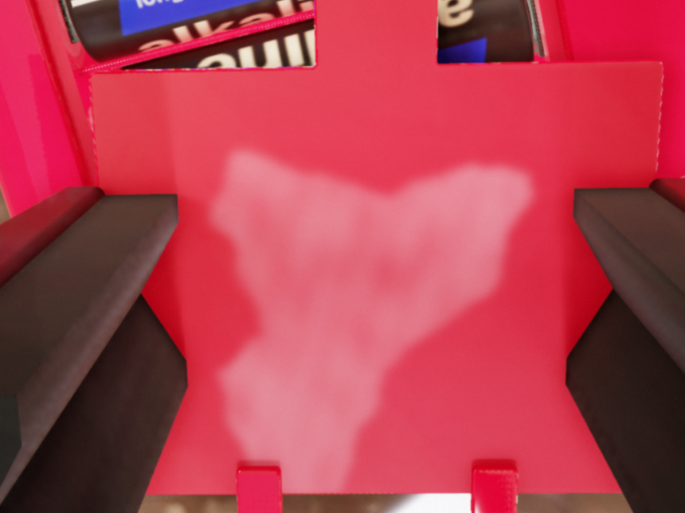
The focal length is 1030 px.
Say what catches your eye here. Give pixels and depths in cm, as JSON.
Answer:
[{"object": "red battery cover", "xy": [328, 315], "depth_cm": 11.0}]

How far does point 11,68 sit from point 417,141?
4.9 centimetres

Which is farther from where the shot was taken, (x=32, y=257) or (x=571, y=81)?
(x=571, y=81)

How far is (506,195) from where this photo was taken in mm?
107

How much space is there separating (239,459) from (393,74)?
0.045 meters

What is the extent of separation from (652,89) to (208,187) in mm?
46

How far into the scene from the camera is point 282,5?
0.398 ft

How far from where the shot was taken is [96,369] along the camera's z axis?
89 mm

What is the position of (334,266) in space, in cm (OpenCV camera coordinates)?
(-0.1, 0.1, 10.9)

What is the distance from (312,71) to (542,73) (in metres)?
0.023

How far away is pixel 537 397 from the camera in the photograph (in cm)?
11.2

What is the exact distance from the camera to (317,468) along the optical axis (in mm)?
115

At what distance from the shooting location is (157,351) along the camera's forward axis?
0.105 meters

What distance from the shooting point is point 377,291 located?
0.109 meters

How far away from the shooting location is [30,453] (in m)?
0.068

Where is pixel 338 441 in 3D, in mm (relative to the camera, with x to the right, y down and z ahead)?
(0, 20, 114)
